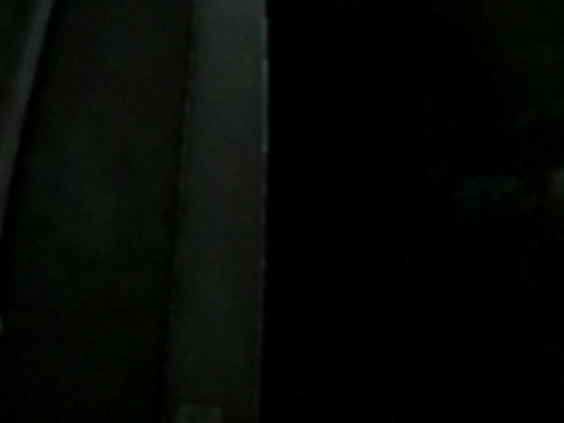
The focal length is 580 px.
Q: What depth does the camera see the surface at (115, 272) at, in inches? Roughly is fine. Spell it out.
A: Seven inches
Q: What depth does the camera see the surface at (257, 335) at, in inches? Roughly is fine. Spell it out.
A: Five inches
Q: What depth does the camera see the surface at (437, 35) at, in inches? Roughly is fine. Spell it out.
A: Eight inches
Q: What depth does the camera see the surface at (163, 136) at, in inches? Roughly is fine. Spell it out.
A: Eight inches
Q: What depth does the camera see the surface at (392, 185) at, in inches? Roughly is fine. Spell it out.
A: Eight inches
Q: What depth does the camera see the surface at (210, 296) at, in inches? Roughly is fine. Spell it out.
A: Five inches
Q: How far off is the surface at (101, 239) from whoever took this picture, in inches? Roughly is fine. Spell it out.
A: Eight inches
